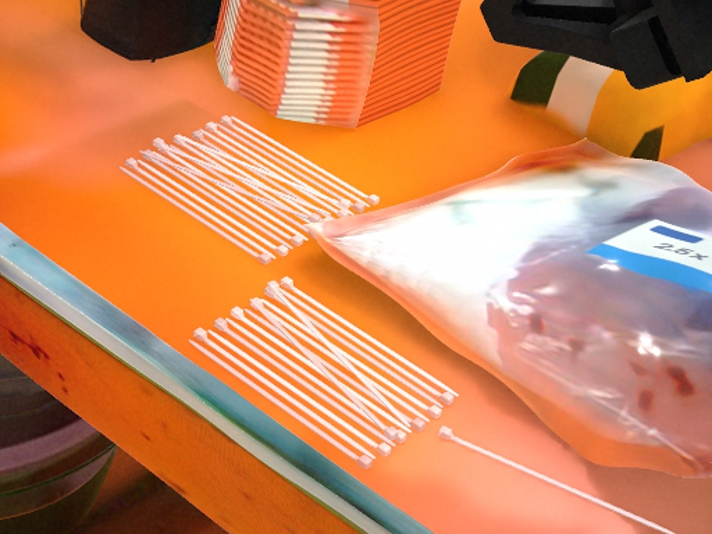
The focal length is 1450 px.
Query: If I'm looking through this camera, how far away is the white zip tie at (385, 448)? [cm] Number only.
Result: 55.4
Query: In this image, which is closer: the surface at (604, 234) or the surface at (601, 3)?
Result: surface at (601, 3)
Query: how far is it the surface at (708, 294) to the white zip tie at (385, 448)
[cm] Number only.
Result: 14.2
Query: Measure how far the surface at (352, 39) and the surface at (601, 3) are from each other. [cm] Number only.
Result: 24.3
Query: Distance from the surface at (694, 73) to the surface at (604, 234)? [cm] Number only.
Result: 19.9
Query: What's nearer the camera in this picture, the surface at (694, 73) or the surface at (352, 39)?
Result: surface at (694, 73)
